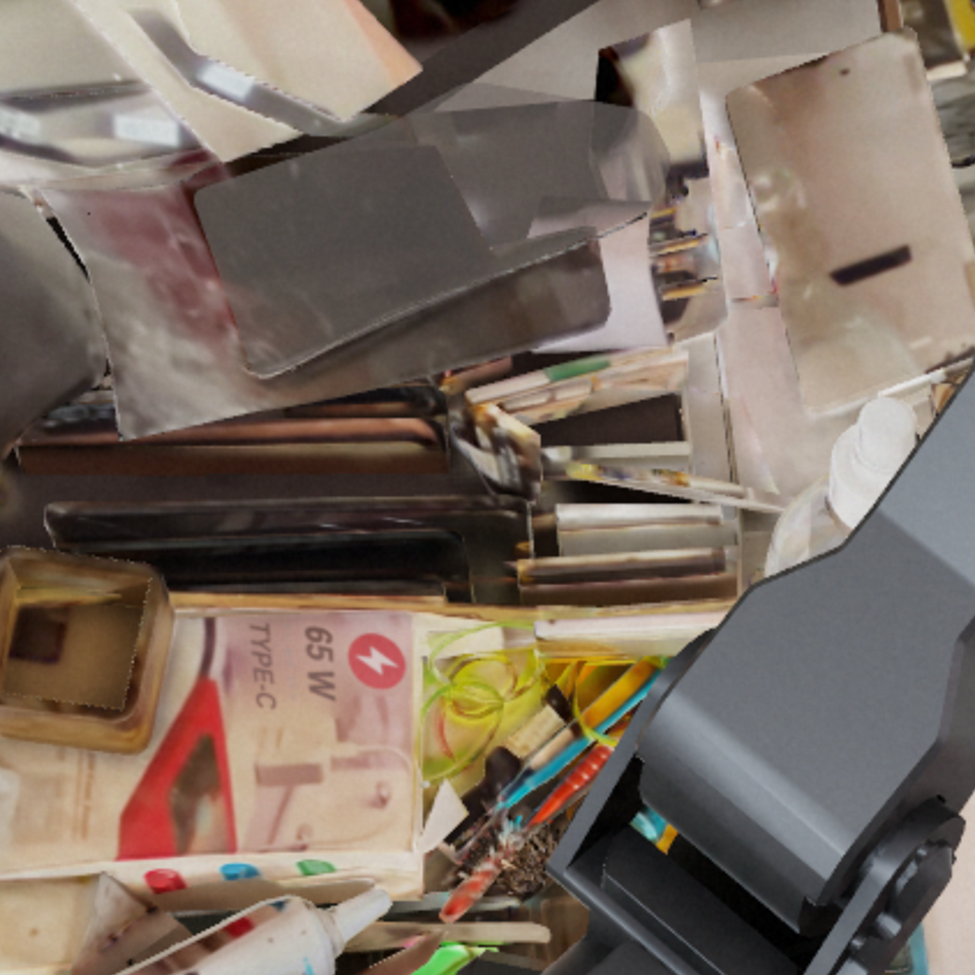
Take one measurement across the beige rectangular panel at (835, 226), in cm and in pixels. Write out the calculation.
Real span ≈ 6.7 cm
Opposite edges: (762, 247), (958, 193)
Apparent span = √((958 - 762)² + (247 - 193)²) = 203 px
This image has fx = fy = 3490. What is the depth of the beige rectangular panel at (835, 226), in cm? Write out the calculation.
Depth = focal length × real span / apparent span = 3490 × 6.7 / 203 = 115.2 cm
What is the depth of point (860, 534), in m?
0.81
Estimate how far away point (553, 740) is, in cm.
111.6
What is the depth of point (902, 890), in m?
0.81
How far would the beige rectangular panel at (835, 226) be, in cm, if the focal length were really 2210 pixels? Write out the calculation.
Depth = focal length × real span / apparent span = 2210 × 6.7 / 203 = 72.9 cm
